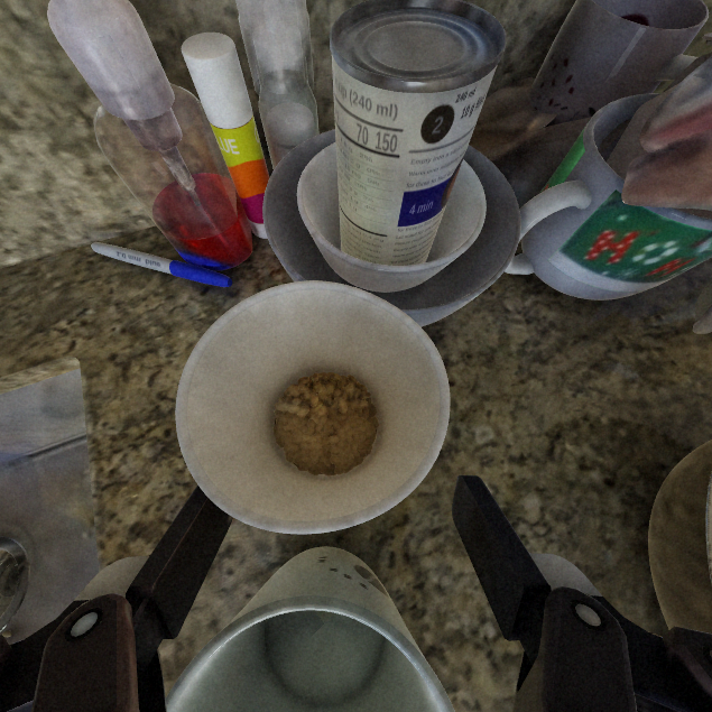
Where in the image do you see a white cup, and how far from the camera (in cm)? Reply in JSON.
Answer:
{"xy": [239, 446], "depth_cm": 10.3}

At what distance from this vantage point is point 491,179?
0.661 feet

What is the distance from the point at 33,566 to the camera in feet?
0.843

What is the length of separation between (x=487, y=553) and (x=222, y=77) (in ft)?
0.844

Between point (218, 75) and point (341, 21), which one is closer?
point (341, 21)

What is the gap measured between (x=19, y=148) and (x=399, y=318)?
29.0 cm

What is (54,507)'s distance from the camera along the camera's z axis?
283 mm

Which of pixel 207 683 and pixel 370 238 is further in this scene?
pixel 370 238

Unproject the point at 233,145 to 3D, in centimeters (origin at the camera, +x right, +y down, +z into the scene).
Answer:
(-8.4, -13.9, 18.5)

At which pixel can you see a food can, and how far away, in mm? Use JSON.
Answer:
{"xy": [433, 67], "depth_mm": 120}

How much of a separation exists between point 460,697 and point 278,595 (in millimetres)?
147

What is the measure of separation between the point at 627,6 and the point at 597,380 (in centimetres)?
31.4

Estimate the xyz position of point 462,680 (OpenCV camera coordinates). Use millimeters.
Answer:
(61, 188, 125)

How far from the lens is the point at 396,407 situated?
13.0 centimetres

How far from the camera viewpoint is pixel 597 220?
0.174 metres

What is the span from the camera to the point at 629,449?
0.185m

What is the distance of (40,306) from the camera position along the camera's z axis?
0.693 ft

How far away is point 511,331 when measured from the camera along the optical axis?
223 mm

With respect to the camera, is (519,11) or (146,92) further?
(519,11)
